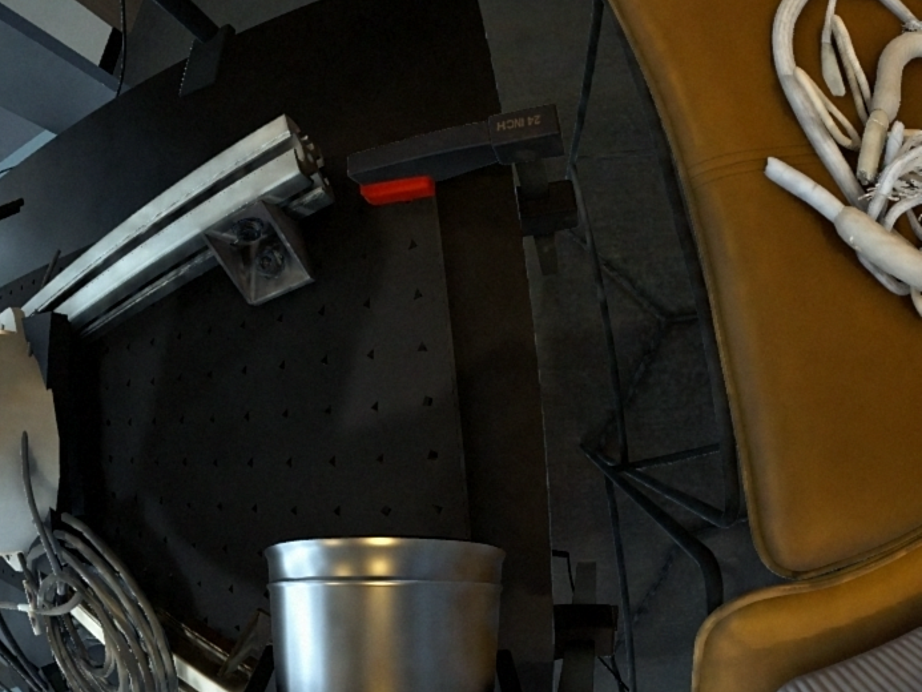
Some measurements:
To line the hand up with the white cord located at (826, 60), how far left or right, and how far up or down?
1: left 27.9 cm; up 28.9 cm 2: right 27.9 cm; up 28.9 cm 3: left 27.9 cm; down 28.9 cm 4: right 27.9 cm; down 28.9 cm
Answer: 2
To line the hand up with the white rope located at (786, 7), how far left or right, and how far up or down?
1: left 25.2 cm; down 32.3 cm 2: right 25.2 cm; up 32.3 cm 3: left 25.2 cm; up 32.3 cm 4: right 25.2 cm; down 32.3 cm
Answer: 2
To line the hand up with the thick white rope located at (888, 249), how far left or right, and how far up or down?
1: left 25.1 cm; down 15.3 cm 2: right 25.1 cm; up 15.3 cm 3: left 25.1 cm; up 15.3 cm 4: right 25.1 cm; down 15.3 cm
Answer: 2
To line the hand up with the brown leather chair located at (801, 383), how far left or right, and how far up or down?
1: left 20.6 cm; up 8.6 cm 2: left 20.6 cm; down 8.6 cm 3: right 20.6 cm; up 8.6 cm 4: right 20.6 cm; down 8.6 cm
Answer: 3
How far is the thick white rope located at (888, 249) from me, looking through this camera?
1: 16.1 cm 2: 84.9 cm 3: 28.0 cm 4: 48.7 cm
Answer: 1
